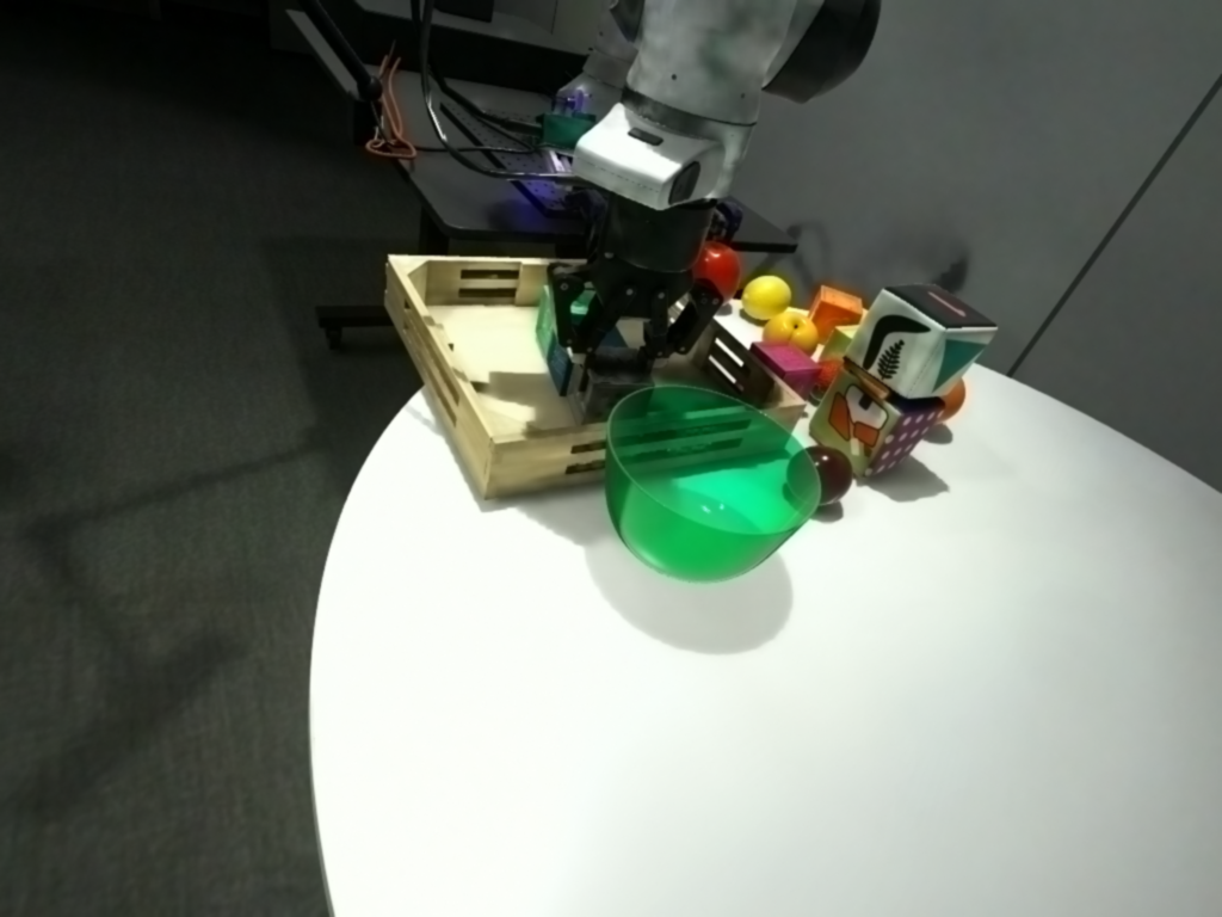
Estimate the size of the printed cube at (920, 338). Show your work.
Actual size ≈ 11.4 cm
Opposite edges: (880, 399), (950, 293)
Apparent size = √((950 - 880)² + (399 - 293)²) = 127 px
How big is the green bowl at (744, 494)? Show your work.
Actual size ≈ 14.9 cm
Opposite edges: (605, 484), (820, 484)
Apparent size = 820 - 605 = 215 px
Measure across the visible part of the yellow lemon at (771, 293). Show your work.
Actual size ≈ 5.8 cm
Opposite edges: (743, 308), (787, 286)
Apparent size = √((787 - 743)² + (308 - 286)²) = 49 px
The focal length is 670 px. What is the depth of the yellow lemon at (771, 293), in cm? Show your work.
Distance from the camera = focal length · actual size / apparent size = 670 · 5.8 / 49 = 79.3 cm
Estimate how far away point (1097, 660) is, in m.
0.513
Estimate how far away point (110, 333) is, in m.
1.660
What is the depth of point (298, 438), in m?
1.542
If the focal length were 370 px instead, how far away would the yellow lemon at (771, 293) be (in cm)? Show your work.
Distance from the camera = focal length · actual size / apparent size = 370 · 5.8 / 49 = 43.8 cm
